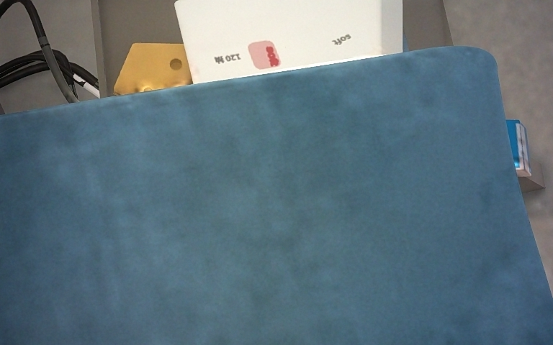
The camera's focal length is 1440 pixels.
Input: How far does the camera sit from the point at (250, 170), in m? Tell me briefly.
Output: Close to 0.661 m.
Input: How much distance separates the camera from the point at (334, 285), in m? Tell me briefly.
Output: 0.647 m or so.
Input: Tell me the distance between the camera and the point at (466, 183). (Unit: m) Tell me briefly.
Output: About 0.662 m.
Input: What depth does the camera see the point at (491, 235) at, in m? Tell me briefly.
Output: 0.656 m.
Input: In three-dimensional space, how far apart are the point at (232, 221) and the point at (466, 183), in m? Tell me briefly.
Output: Around 0.110 m.
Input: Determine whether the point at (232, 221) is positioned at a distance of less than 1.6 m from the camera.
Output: Yes
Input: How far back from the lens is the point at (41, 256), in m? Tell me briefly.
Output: Somewhere near 0.646 m.
